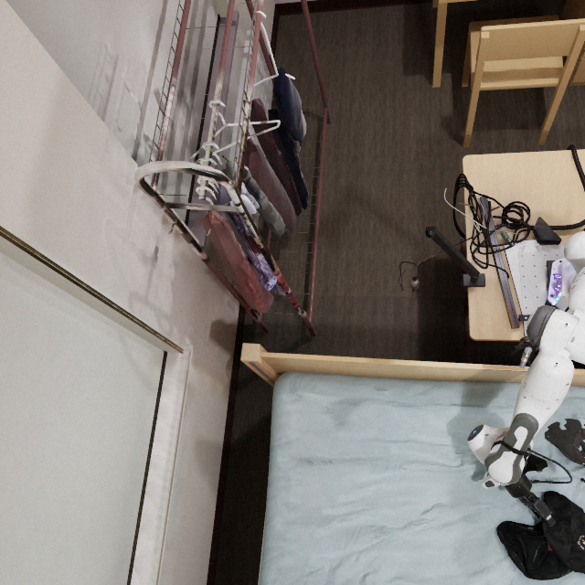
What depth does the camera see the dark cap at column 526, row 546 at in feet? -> 5.7
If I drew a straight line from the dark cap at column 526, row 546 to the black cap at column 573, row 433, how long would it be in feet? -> 1.3
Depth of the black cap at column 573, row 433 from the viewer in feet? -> 6.1
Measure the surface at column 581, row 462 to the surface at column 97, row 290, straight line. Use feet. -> 5.3
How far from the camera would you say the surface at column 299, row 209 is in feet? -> 9.2
